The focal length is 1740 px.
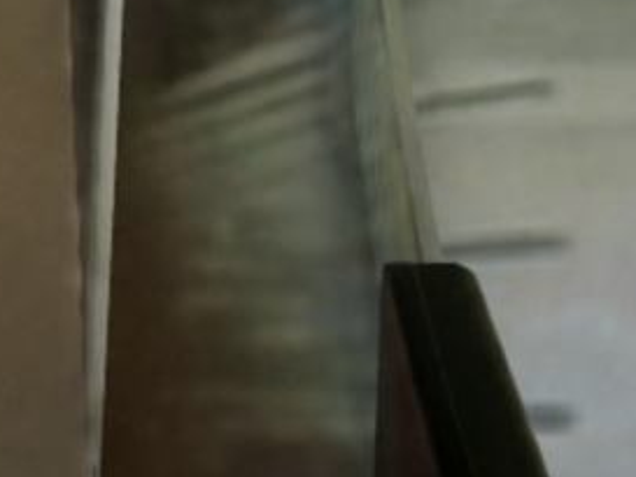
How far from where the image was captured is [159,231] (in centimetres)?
27.2

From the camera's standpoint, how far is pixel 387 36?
10.63 inches

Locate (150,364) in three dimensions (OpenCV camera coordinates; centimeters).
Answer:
(-2.4, 1.8, 25.1)

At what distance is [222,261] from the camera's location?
0.863ft

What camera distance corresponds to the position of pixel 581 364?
281mm

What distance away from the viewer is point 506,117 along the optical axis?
11.54 inches

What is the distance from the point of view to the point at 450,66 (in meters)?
0.300

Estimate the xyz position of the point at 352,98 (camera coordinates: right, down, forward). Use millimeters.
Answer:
(5, -22, 281)

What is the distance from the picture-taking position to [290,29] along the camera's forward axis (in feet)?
0.985

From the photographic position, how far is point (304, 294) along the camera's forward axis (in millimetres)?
252

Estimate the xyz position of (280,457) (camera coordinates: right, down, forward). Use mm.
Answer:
(-5, 29, 229)

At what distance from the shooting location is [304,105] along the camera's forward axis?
0.931 feet
